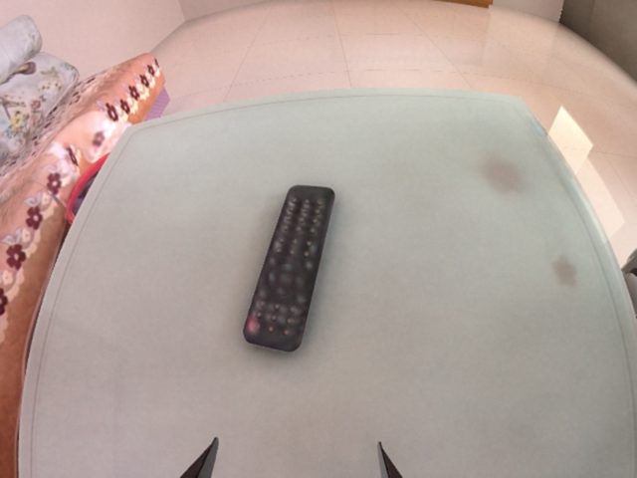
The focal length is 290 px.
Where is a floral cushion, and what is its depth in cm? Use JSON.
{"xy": [29, 83], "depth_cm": 67.9}
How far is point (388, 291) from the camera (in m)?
0.23
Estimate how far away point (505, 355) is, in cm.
18.9
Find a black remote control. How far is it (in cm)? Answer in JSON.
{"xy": [280, 298], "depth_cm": 21.8}
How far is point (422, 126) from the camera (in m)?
0.34
